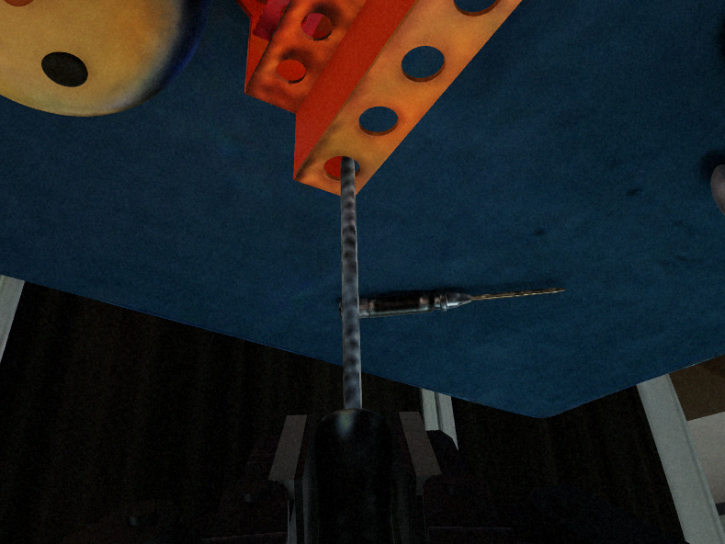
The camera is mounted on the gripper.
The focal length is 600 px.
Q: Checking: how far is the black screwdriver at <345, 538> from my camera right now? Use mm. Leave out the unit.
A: 134
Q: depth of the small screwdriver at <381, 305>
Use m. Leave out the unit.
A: 0.452
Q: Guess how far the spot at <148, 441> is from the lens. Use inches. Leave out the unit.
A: 21.7
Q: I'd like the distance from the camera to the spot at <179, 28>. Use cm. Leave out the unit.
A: 19.1
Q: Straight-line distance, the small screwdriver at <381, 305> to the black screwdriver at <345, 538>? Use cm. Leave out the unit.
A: 32.0
